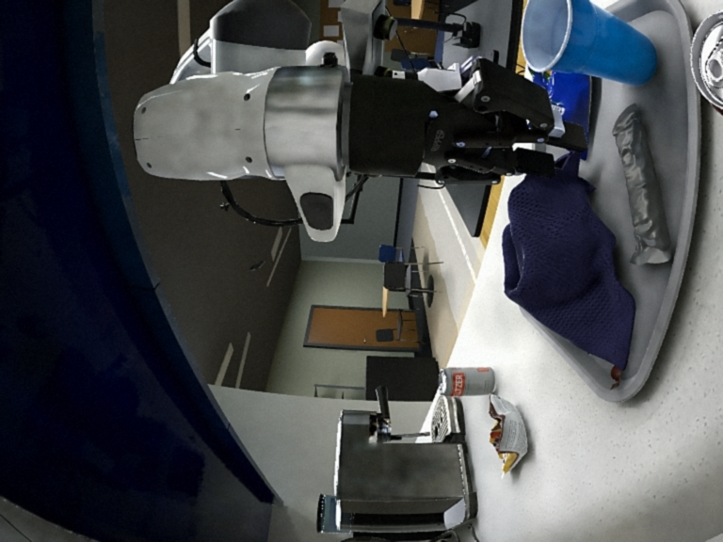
(1) Quick one: the blue plastic cup at (552, 32) or the espresso machine at (404, 472), which is farther out from the camera?
1: the espresso machine
2: the blue plastic cup
Solution: 1: the espresso machine
(2) Quick one: the navy blue towel at (558, 213) or the foil-wrapped bar at (630, 144), which is farther out from the camera?
1: the navy blue towel
2: the foil-wrapped bar
Solution: 1: the navy blue towel
(3) Quick one: the dark blue panel at (242, 455) or the point at (44, 224), which is farther out from the camera?
1: the dark blue panel at (242, 455)
2: the point at (44, 224)
Solution: 1: the dark blue panel at (242, 455)
(4) Quick one: the point at (484, 495) or the point at (218, 390), which is farther out from the camera?
1: the point at (218, 390)
2: the point at (484, 495)
Solution: 1: the point at (218, 390)
(5) Quick one: the point at (181, 338) or the point at (554, 518), which is farther out from the camera?
1: the point at (181, 338)
2: the point at (554, 518)
Solution: 1: the point at (181, 338)
(6) does the point at (462, 199) exceed 40 cm in distance from the camera
1: No
2: Yes
Solution: 2: Yes
(7) From where this photo was taken, how far away is the point at (252, 469)?
1: 174.0 cm
2: 122.3 cm
3: 86.0 cm
4: 247.5 cm
Solution: 3: 86.0 cm
